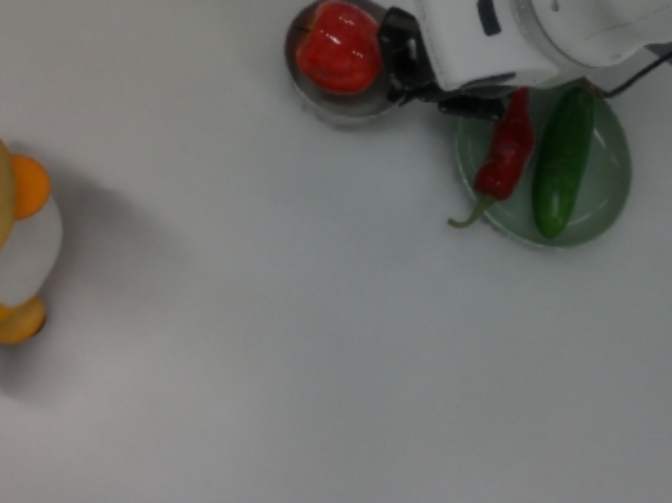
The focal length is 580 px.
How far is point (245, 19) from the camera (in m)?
0.554
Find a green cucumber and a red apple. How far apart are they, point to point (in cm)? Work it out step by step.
Green cucumber: at (553, 173), depth ~ 55.8 cm
Red apple: at (327, 52), depth ~ 47.7 cm
Gap across the image ~ 23.1 cm
Depth gap = 55.8 - 47.7 = 8.1 cm
Total distance = sqrt(gap across the image**2 + depth gap**2) = sqrt(23.1**2 + 8.1**2) = 24.5 cm
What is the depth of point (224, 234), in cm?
49.9
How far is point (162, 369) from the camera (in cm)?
46.0
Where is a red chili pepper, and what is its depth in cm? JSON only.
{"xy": [504, 141], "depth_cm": 54.9}
